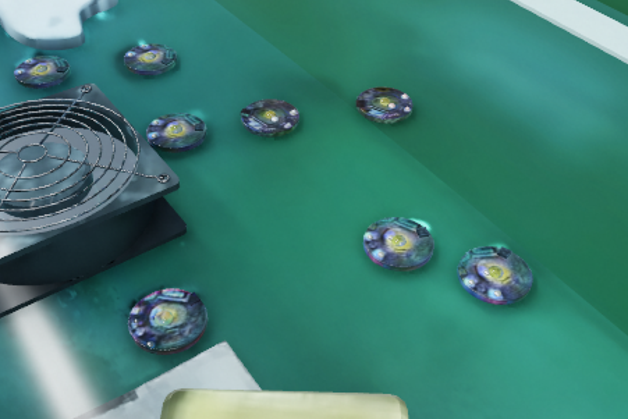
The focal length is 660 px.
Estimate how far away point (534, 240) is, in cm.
38.7
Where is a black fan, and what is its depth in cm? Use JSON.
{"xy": [16, 206], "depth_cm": 35.6}
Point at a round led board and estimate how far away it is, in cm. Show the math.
Position in the image: (482, 263)
Opposite edges: (457, 275), (531, 275)
Size in the image = 531 - 457 = 74 px
Actual size ~ 4.1 cm
Distance = focal length * actual size / size in the image = 660 * 4.1 / 74 = 36.6 cm
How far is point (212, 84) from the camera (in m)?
0.49
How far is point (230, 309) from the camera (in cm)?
34.9
